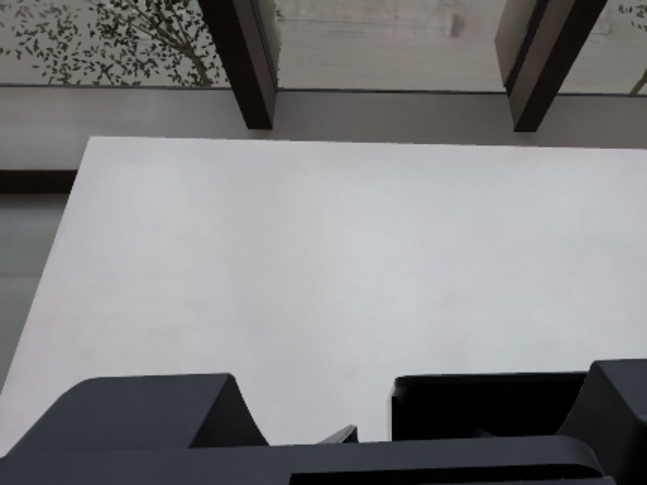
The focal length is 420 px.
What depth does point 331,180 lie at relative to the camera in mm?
364

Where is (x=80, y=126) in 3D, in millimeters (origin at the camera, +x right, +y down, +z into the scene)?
(-633, -311, 1285)

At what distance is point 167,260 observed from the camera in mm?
348

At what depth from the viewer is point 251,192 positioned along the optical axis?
367mm

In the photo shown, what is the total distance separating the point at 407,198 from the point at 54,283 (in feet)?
0.898

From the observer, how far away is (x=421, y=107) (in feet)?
3.988

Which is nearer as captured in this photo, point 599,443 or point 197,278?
point 599,443

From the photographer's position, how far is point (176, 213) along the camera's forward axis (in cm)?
36.5

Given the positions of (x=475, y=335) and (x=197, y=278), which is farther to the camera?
(x=197, y=278)

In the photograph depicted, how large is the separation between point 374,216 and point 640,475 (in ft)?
1.017

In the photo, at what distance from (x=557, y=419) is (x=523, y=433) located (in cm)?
2.1

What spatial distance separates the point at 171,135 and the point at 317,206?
100.7cm

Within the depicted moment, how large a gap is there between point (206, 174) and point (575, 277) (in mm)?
318

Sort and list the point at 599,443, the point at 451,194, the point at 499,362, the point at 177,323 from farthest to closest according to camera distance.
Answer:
the point at 451,194 > the point at 177,323 > the point at 499,362 > the point at 599,443

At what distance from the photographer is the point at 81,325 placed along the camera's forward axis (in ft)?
1.090

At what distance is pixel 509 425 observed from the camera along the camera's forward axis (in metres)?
0.204

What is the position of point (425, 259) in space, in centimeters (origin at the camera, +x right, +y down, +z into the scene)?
(8.5, 1.4, 32.4)

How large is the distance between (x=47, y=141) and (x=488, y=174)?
1.272 meters

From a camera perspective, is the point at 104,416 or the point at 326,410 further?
the point at 326,410

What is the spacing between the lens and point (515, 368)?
0.280m

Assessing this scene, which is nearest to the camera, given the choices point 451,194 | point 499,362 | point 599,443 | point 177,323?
point 599,443

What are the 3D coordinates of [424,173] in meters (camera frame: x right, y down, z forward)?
(0.092, -0.061, 0.359)

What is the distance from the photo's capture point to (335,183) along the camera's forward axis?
36.3cm
